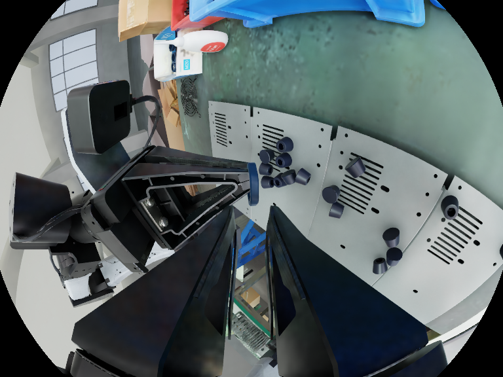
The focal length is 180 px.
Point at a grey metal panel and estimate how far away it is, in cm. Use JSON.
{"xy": [410, 179], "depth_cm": 11.2}
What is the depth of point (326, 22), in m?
0.110
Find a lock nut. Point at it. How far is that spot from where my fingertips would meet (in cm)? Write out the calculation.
Where the fingertips would meet: at (250, 216), depth ≈ 9.1 cm
Lock nut: at (251, 200), depth ≈ 10.4 cm
Forward = object depth − fingertip depth = 10.4 − 9.1 = 1.3 cm
Right of the fingertips ≈ 0.1 cm
Down from the fingertips ≈ -0.7 cm
Distance = √(forward² + right² + down²) = √(1.3² + 0.1² + (-0.7)²) = 1.5 cm
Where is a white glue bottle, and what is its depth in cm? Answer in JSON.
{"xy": [209, 37], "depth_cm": 18.3}
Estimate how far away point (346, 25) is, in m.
0.099
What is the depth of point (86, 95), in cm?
5.7
